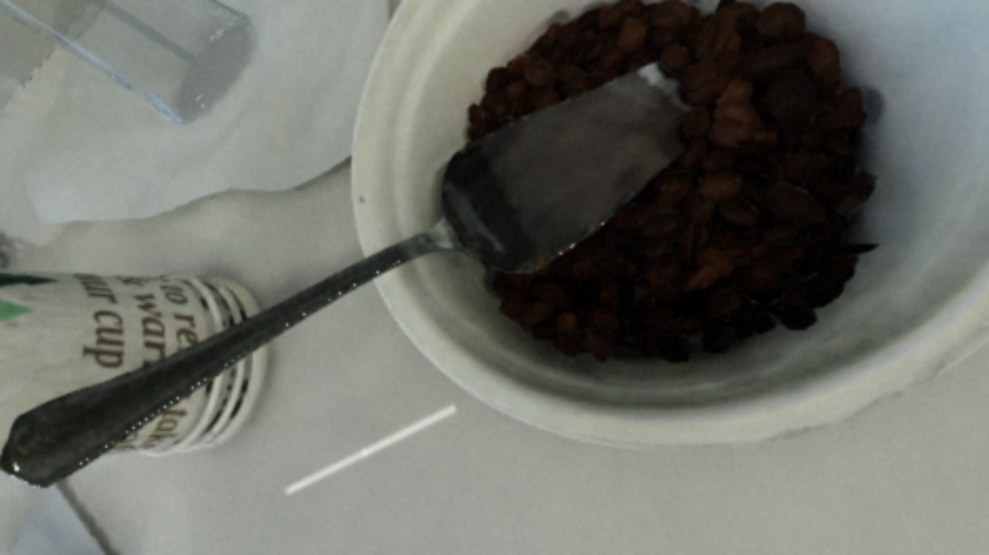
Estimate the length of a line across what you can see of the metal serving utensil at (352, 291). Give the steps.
Physical span ≈ 20.0 cm
Edge pixels: (20, 479), (690, 102)
Span in the image = √((690 - 20)² + (479 - 102)²) = 769 px
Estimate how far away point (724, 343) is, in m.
0.094
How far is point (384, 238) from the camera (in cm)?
11.6
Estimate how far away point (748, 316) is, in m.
0.094
